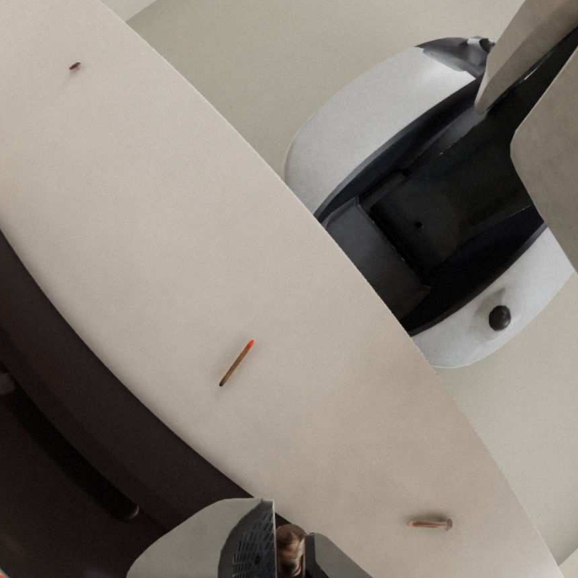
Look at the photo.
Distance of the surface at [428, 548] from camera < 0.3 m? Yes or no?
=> Yes
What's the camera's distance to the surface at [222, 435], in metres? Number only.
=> 0.150
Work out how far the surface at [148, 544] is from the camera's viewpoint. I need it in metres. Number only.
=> 0.115
